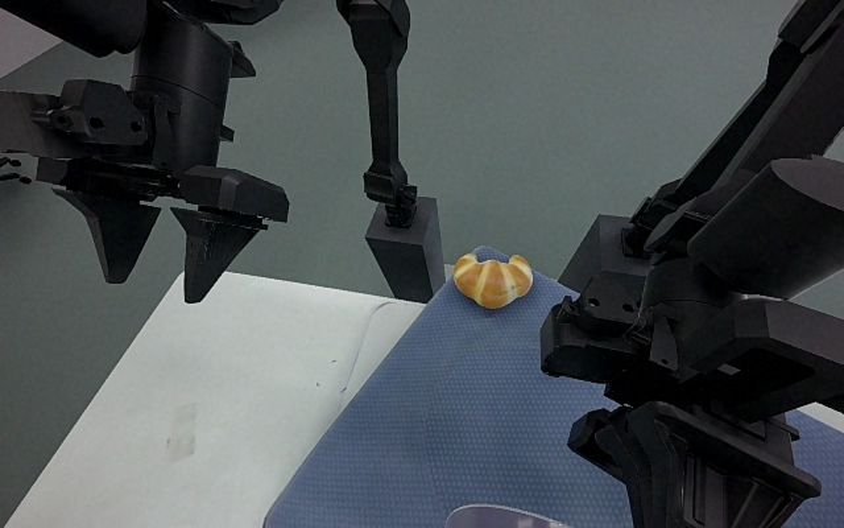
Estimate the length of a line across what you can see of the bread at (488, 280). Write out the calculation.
Real size ≈ 9.4 cm
Edges: (455, 280), (531, 282)
Apparent size = √((531 - 455)² + (282 - 280)²) = 76 px
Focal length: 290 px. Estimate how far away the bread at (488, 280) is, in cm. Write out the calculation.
Depth = focal length × real size / apparent size = 290 × 9.4 / 76 = 35.9 cm
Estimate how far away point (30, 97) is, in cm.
14.5
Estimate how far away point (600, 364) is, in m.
0.184
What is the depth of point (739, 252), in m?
0.160
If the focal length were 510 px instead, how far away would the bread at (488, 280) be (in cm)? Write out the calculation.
Depth = focal length × real size / apparent size = 510 × 9.4 / 76 = 63.1 cm
